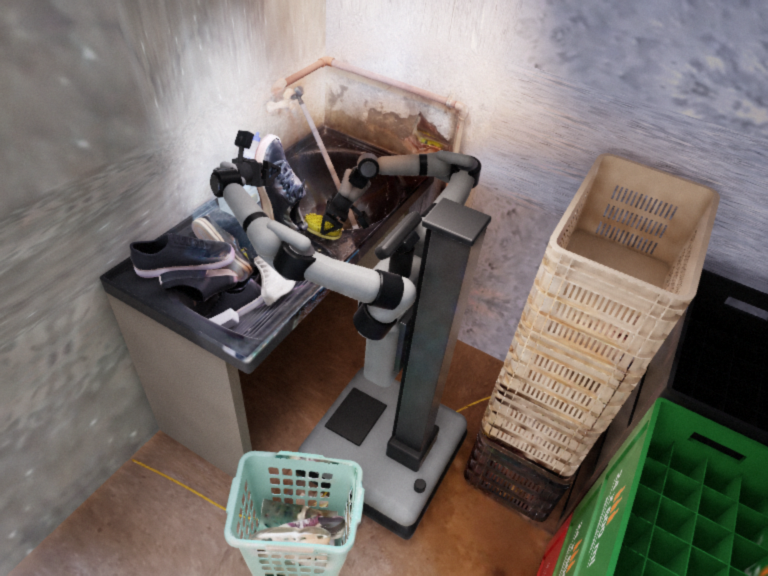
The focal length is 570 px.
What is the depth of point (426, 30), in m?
1.811
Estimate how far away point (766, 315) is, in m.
1.794
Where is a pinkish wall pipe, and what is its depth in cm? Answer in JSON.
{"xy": [413, 89], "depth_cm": 193.1}
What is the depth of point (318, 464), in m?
1.719
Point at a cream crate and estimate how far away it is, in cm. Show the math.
Position in the image: (568, 383)
Opposite edges: (506, 356), (624, 401)
Size in pixels = sqrt((624 - 506)^2 + (401 - 356)^2) = 126 px
Real size: about 34.5 cm
Distance = focal length * real size / size in pixels = 570 * 34.5 / 126 = 156.1 cm
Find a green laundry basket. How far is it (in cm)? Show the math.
Position in the image: (350, 472)
Opposite edges: (226, 509), (360, 522)
Size in pixels = sqrt((360 - 226)^2 + (522 - 509)^2) = 135 px
Real size: about 37.6 cm
Distance = focal length * real size / size in pixels = 570 * 37.6 / 135 = 158.8 cm
